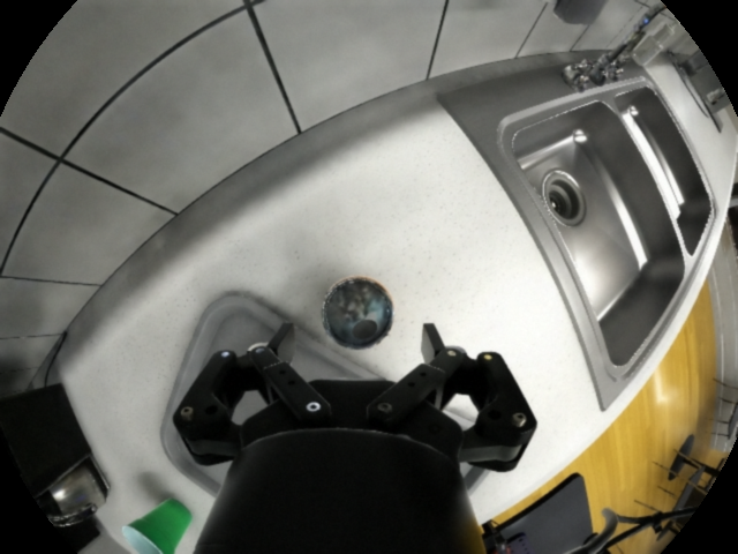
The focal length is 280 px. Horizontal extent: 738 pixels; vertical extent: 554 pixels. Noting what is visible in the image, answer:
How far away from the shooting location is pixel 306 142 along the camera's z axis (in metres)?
0.323

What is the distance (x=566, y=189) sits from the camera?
0.475m

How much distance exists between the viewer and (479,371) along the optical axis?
12.6 centimetres

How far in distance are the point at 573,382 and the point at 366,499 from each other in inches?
15.97

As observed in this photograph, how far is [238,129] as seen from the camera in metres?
0.250

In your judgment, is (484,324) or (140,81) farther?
(484,324)

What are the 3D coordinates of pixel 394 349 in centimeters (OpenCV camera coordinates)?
(2.9, 8.1, 30.4)

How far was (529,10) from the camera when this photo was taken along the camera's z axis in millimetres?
215

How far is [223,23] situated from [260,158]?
0.203m

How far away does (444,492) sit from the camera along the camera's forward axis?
4.6 centimetres

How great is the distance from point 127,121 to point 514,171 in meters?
0.440

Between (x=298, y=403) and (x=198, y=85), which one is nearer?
(x=298, y=403)

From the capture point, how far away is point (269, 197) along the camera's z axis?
317 millimetres

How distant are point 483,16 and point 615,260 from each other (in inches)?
21.18

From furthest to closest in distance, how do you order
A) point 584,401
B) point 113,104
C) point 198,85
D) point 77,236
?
point 584,401, point 77,236, point 198,85, point 113,104

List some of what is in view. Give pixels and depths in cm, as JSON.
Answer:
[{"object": "green plastic cup", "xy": [172, 515], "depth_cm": 24.1}, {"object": "can", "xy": [371, 309], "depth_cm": 20.6}]

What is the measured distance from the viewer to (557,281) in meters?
0.307

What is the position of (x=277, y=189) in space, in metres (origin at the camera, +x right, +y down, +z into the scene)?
(-0.113, -0.107, 0.318)
